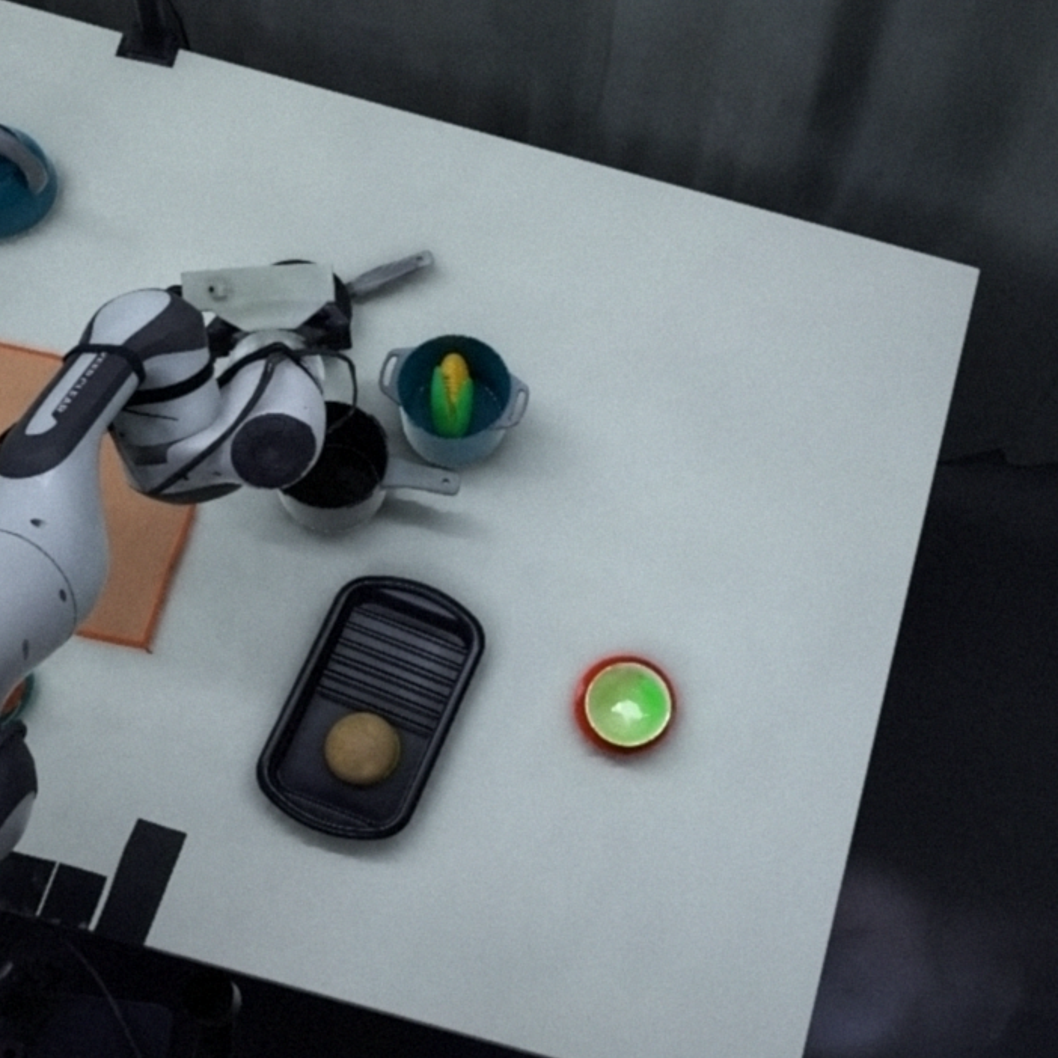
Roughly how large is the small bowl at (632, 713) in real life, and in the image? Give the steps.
Actual size ≈ 8.1 cm
Edges: (586, 704), (670, 704)
Apparent size = 670 − 586 = 84 px
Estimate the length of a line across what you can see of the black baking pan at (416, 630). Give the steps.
Actual size ≈ 25.7 cm
Edges: (314, 830), (430, 586)
Apparent size = √((430 − 314)² + (830 − 586)²) = 270 px
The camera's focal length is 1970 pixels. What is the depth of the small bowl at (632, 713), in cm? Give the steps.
Distance from the camera = focal length × actual size ÷ apparent size = 1970 × 8.1 ÷ 84 = 190.0 cm
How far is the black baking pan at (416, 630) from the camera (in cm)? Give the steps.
Distance from the camera = focal length × actual size ÷ apparent size = 1970 × 25.7 ÷ 270 = 187.5 cm
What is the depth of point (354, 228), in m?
2.088
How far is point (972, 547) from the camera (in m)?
2.881
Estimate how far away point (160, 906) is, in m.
1.811
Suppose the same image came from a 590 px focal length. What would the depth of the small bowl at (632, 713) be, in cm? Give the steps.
Distance from the camera = focal length × actual size ÷ apparent size = 590 × 8.1 ÷ 84 = 56.9 cm
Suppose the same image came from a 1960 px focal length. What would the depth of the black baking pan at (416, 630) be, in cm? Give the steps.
Distance from the camera = focal length × actual size ÷ apparent size = 1960 × 25.7 ÷ 270 = 186.6 cm
